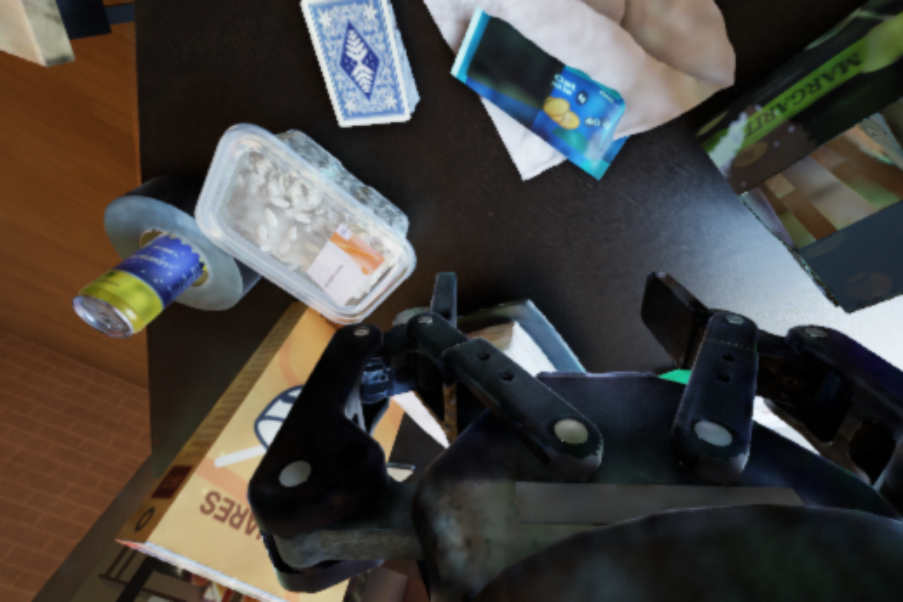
The clear snack container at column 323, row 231 and the snack bar at column 539, row 95, which one is more close to the robot fingers?
The snack bar

how much do i slide the jaws over and up or down so they're lined up on the dark bottle carrier at column 882, row 224
Right by 181 mm / up by 14 mm

How far must the jaws travel forward to reach the level of the dark bottle carrier at column 882, row 224?
Approximately 51 mm

